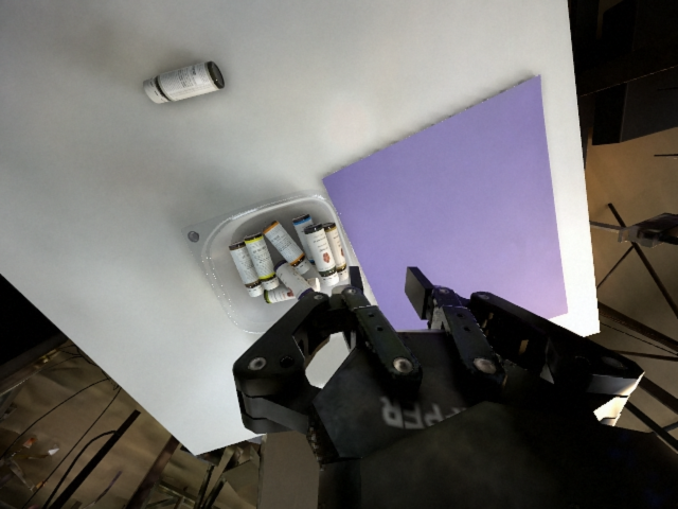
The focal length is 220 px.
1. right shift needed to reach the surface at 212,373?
No.
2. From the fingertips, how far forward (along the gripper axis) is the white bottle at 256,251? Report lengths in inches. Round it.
5 in.
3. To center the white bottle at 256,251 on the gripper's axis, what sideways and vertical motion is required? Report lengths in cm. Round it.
14 cm to the left and 2 cm down.
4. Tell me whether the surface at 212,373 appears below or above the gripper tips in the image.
Below.
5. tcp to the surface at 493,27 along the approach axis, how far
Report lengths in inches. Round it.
5 in.
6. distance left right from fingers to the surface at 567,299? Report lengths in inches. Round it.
12 in to the right.
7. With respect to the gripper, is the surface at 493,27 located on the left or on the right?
Right.
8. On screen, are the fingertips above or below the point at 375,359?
Above.
